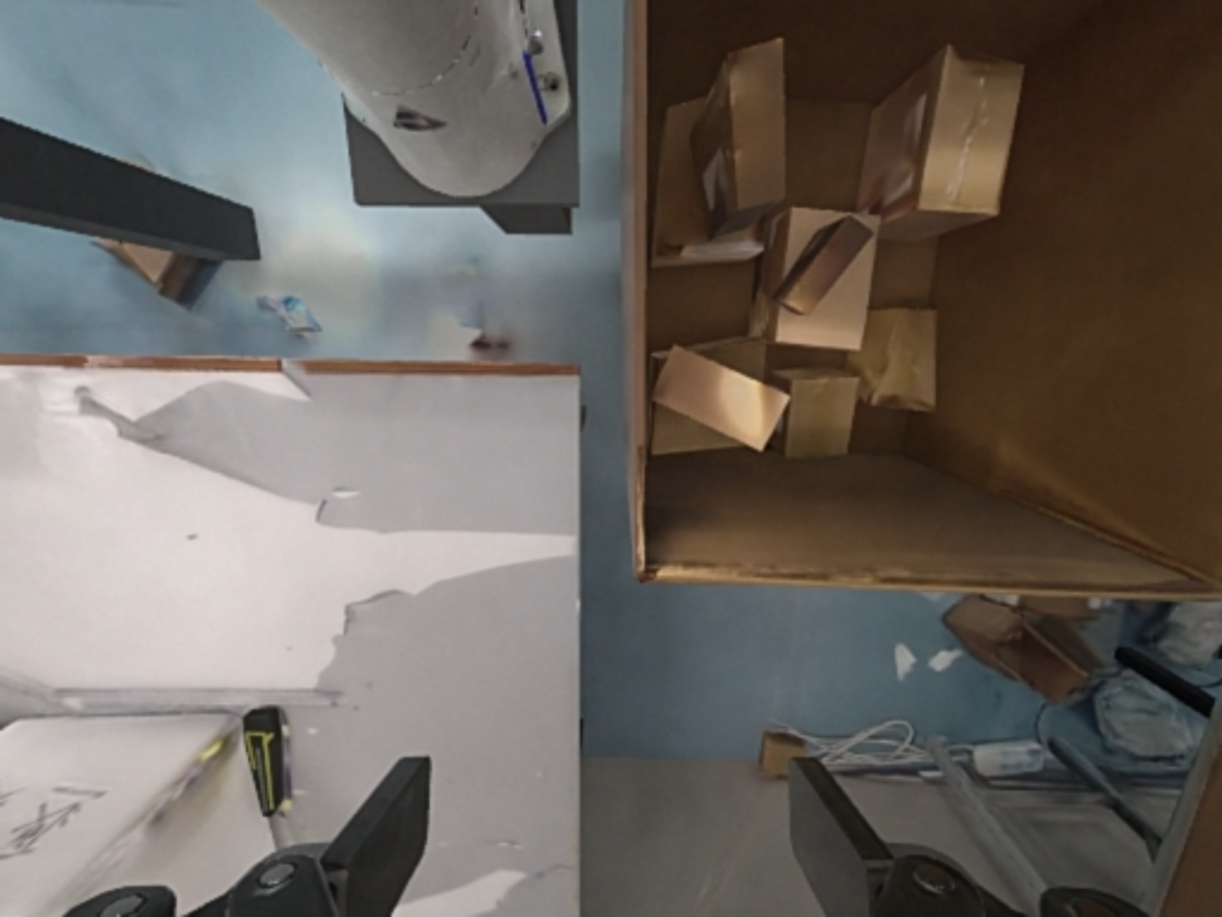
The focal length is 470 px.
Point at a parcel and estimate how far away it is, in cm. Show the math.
Position in the image: (753, 419)
Opposite edges: (661, 370), (775, 423)
Span in pixels = √((775 − 661)² + (423 − 370)²) = 126 px
True span ≈ 17.6 cm
Distance = focal length × true span ÷ span in pixels = 470 × 17.6 ÷ 126 = 65.7 cm
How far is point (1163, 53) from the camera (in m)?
0.511
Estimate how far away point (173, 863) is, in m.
0.474
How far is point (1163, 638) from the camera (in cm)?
129.5
